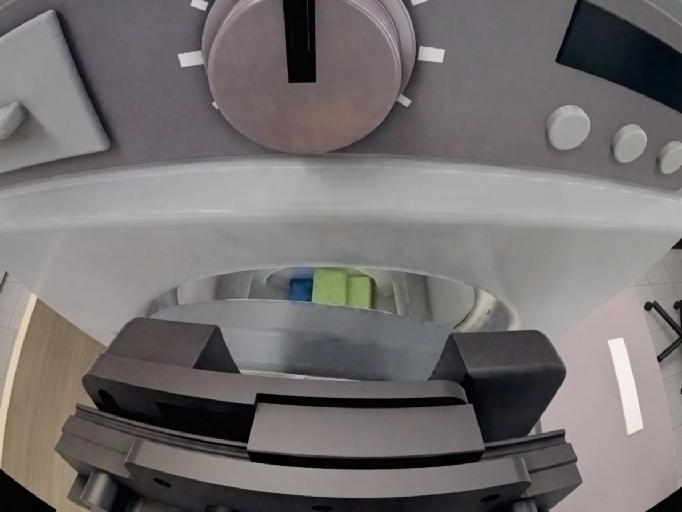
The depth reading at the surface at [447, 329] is fourteen centimetres.
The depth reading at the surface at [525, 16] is six centimetres.
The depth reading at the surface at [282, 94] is six centimetres.
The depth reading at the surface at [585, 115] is eight centimetres.
